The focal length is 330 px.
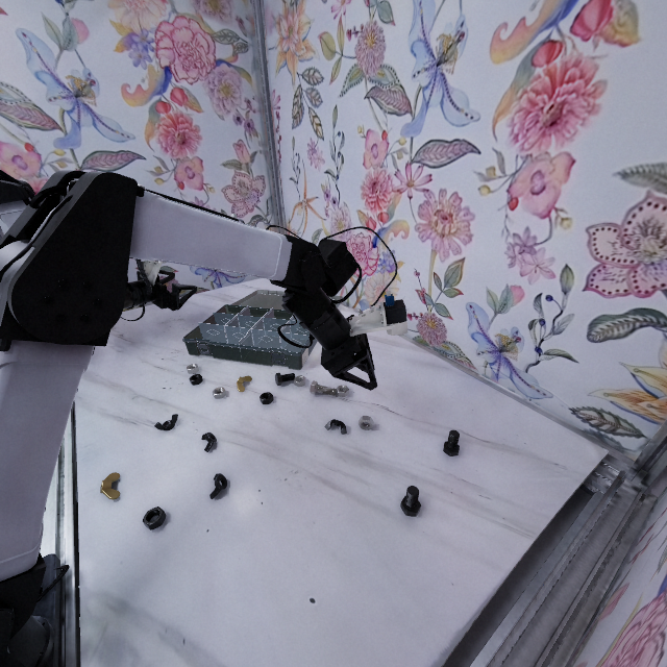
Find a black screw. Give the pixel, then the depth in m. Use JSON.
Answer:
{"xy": [411, 504], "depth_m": 0.432}

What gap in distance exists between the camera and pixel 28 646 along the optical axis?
0.29m

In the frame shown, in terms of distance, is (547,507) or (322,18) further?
(322,18)

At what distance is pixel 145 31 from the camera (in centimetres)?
84.9

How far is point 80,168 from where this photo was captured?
0.88 meters

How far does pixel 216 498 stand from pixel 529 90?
2.532 ft

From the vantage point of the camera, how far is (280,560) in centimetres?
39.5

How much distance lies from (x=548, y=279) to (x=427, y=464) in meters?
0.38

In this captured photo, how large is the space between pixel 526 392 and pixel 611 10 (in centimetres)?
58.0

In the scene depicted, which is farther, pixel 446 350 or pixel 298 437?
pixel 446 350

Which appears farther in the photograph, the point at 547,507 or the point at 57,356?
the point at 547,507

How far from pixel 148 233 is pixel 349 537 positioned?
1.342 ft

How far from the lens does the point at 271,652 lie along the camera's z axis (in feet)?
1.06

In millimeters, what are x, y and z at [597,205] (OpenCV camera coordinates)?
(388, -188, 480)

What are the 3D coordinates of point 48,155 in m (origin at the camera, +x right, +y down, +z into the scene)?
(-0.732, -0.456, 0.838)

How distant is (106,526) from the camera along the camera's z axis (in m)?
0.44

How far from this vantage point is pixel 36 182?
846 millimetres

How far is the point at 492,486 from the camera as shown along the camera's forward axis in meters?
0.47
